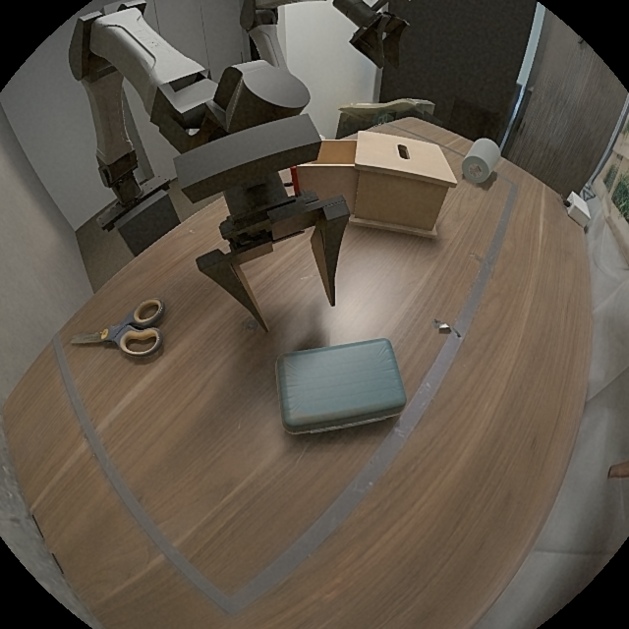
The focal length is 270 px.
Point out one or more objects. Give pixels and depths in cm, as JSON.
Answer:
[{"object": "light wooden box", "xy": [389, 187], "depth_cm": 34.4}, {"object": "scissors", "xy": [111, 334], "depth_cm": 29.2}, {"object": "light blue container", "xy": [307, 399], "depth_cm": 22.4}, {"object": "white power outlet box", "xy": [578, 203], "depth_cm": 46.9}, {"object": "grey tapered cylinder", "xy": [483, 161], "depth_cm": 45.9}]

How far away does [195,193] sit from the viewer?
0.142m

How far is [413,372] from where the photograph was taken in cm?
28.4

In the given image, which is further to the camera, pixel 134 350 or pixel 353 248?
pixel 353 248

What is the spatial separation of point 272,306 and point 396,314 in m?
0.157

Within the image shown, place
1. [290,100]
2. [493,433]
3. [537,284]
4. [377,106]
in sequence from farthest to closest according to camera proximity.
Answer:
[377,106] → [537,284] → [493,433] → [290,100]

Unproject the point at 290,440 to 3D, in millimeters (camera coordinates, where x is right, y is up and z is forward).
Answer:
(-24, -128, 248)

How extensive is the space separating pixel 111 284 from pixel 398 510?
518 millimetres

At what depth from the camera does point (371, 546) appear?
0.187 m

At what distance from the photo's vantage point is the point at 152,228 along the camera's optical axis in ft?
1.685

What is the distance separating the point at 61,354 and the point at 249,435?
13.80 inches

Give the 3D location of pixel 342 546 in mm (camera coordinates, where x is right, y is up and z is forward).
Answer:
(27, -228, 188)

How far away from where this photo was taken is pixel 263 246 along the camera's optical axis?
0.790ft

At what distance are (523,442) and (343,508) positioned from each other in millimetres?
233

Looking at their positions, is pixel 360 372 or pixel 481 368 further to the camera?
pixel 481 368

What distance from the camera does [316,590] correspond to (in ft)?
0.528

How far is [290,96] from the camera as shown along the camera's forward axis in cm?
15.0

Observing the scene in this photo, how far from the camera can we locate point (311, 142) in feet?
0.452
